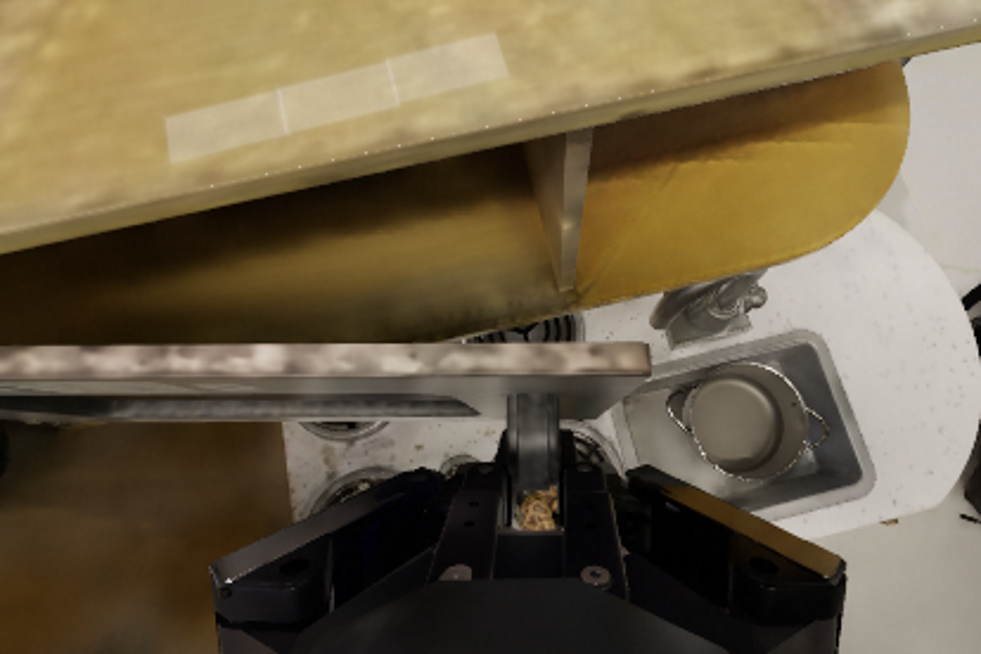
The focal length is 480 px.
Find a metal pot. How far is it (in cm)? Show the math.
Pixel: (761, 418)
Opposite edges: (698, 457), (791, 383)
Span in the image = sqrt((791 - 698)^2 + (457 - 383)^2) = 119 px
Real span ≈ 13.6 cm
Distance from the camera = focal length * real span / span in the image = 480 * 13.6 / 119 = 54.9 cm
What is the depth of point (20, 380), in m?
0.123
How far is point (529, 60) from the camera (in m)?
0.126
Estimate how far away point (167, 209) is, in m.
0.123
